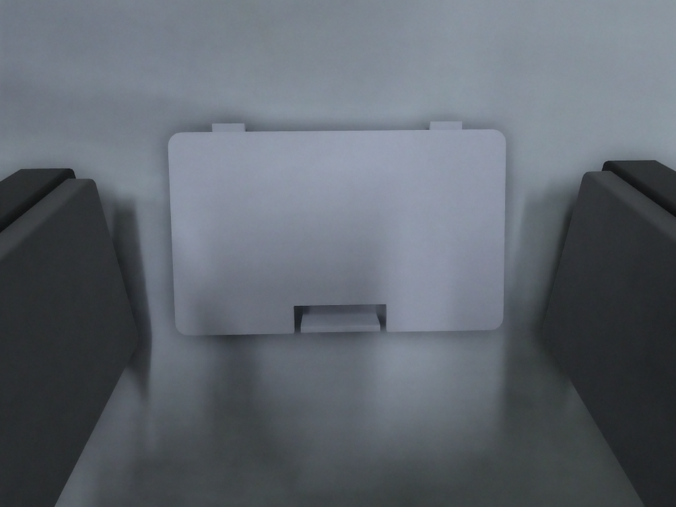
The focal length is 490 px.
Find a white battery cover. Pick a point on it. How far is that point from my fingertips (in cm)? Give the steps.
Where the fingertips would meet: at (341, 262), depth ≈ 6.9 cm
White battery cover: at (245, 269), depth ≈ 7.3 cm
Ahead = object depth − fingertip depth = 7.3 − 6.9 = 0.4 cm
Right of the fingertips ≈ -1.4 cm
Down from the fingertips ≈ 0.1 cm
Total distance = √(ahead² + right² + down²) = √(0.4² + (-1.4)² + 0.1²) = 1.5 cm
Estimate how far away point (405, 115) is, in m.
0.076
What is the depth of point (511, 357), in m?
0.084
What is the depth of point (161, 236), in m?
0.078
